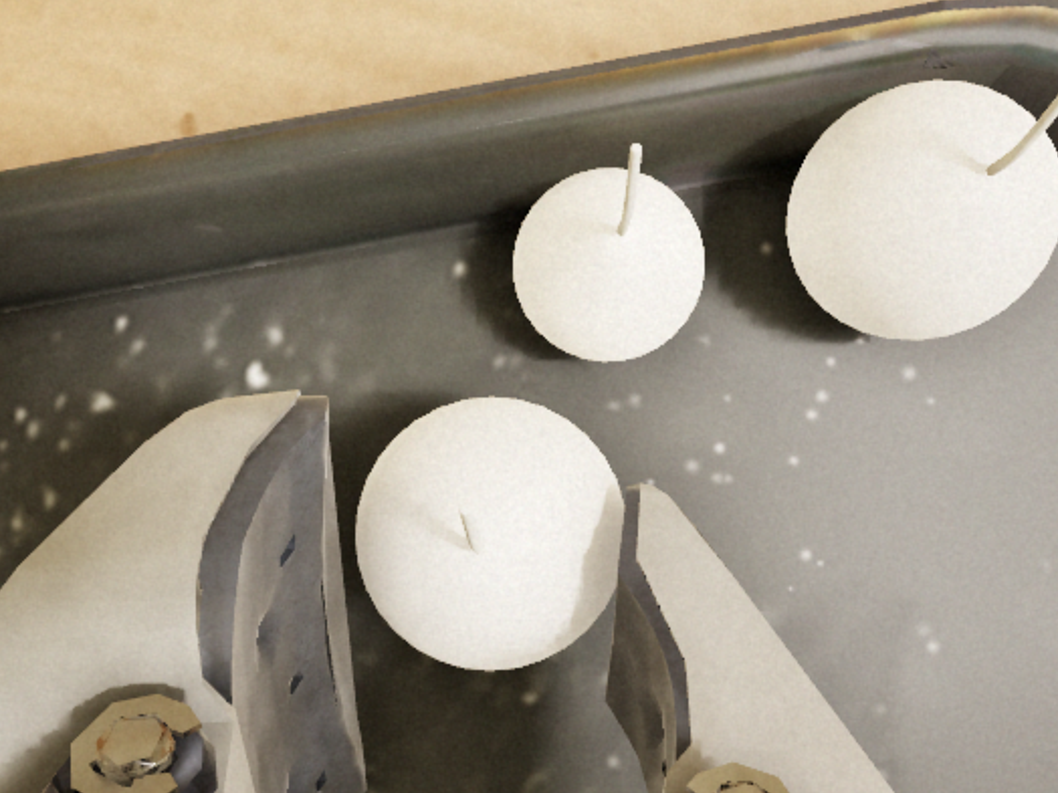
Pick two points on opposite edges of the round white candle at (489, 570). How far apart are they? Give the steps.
Physical size ≈ 3.0 cm
Opposite edges: (489, 397), (489, 669)
Apparent size = 669 - 397 = 272 px
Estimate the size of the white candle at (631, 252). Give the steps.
Physical size ≈ 2.4 cm
Opposite edges: (523, 309), (693, 220)
Apparent size = √((693 - 523)² + (309 - 220)²) = 192 px
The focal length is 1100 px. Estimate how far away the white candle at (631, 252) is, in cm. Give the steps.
Distance = focal length × physical size / apparent size = 1100 × 2.4 / 192 = 13.8 cm
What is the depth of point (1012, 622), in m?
0.154
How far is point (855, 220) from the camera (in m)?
0.125
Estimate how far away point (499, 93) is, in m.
0.134
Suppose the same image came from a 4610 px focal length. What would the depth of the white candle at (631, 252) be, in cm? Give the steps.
Distance = focal length × physical size / apparent size = 4610 × 2.4 / 192 = 57.6 cm
